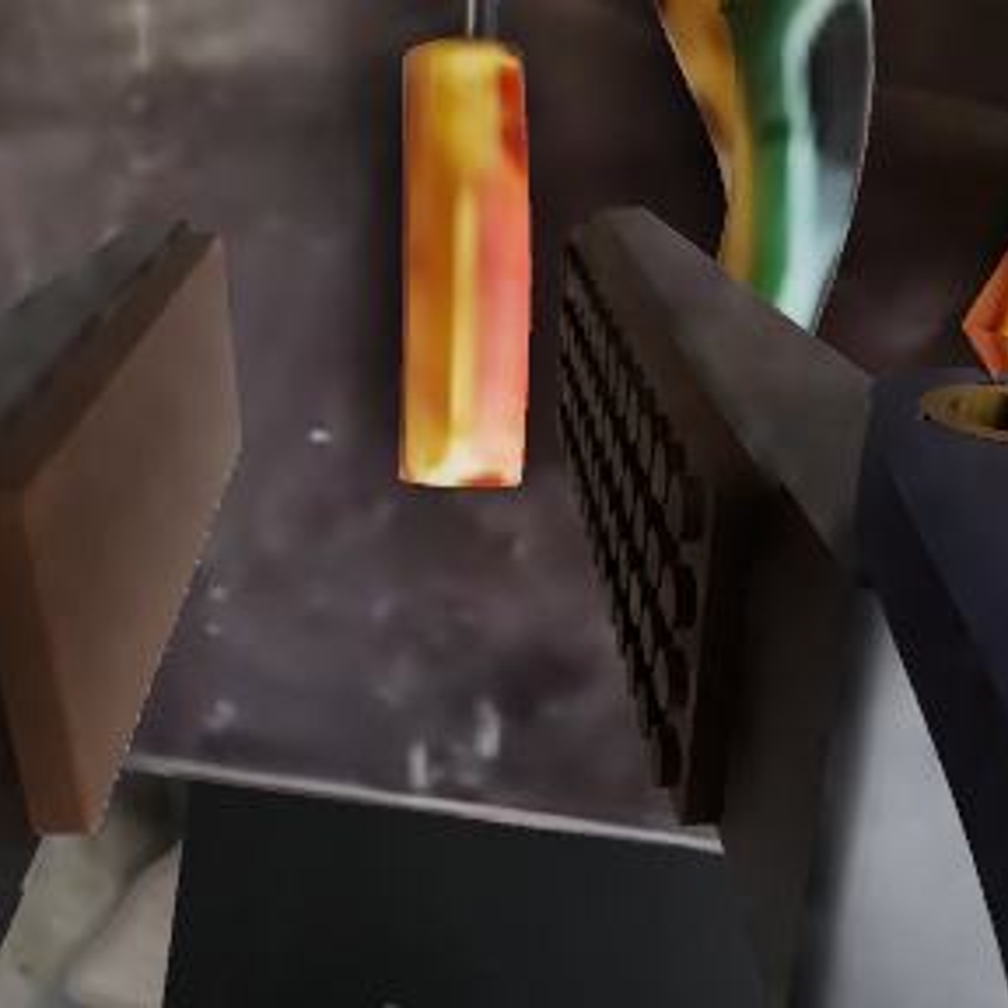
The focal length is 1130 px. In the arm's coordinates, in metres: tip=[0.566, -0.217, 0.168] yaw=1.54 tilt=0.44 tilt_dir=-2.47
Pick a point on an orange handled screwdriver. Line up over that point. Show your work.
Orange handled screwdriver: at (439, 124)
Going straight down, the gripper lands at: (574, 354)
Gap right in the image ≈ -0.017 m
Gap up in the image ≈ 0.034 m
Image right, in the arm's axes = (cos(yaw), sin(yaw)) = (cos(1.54), sin(1.54)) = (0.031, 1.000)
Image up, in the arm's axes = (-sin(yaw), cos(yaw)) = (-1.000, 0.031)
Move = gap right * image right + gap up * image up = -0.017 * (0.031, 1.000) + 0.034 * (-1.000, 0.031) = (-0.035, -0.016) m
Goal = tip + move = (0.566, -0.217) + (-0.035, -0.016) = (0.531, -0.233) m
Length of the move = sqrt((-0.035)^2 + (-0.016)^2) = 0.038 m
Lined up before the move (within 0.02 m)? 0.038 >= 0.02, so no
